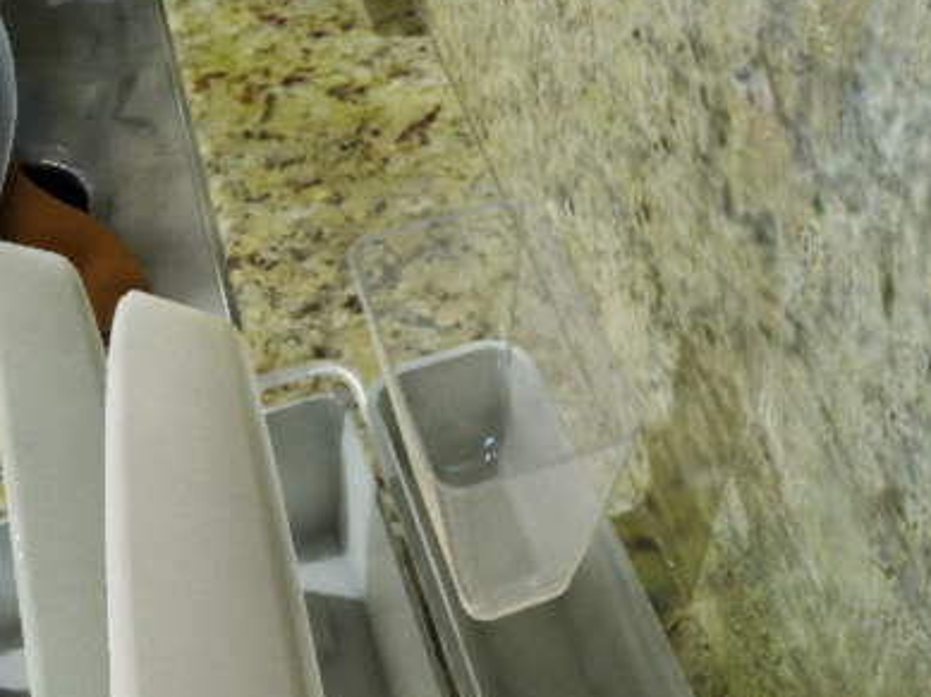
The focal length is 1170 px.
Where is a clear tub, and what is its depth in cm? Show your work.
Pixel: (549, 384)
Edges: (445, 213), (575, 569)
Size in the image = sqrt((575 - 445)^2 + (569 - 213)^2) = 379 px
True size: about 10.1 cm
Depth = focal length * true size / size in the image = 1170 * 10.1 / 379 = 31.2 cm
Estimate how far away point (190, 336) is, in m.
0.136
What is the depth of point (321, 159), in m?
0.536
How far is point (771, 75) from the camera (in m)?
0.252
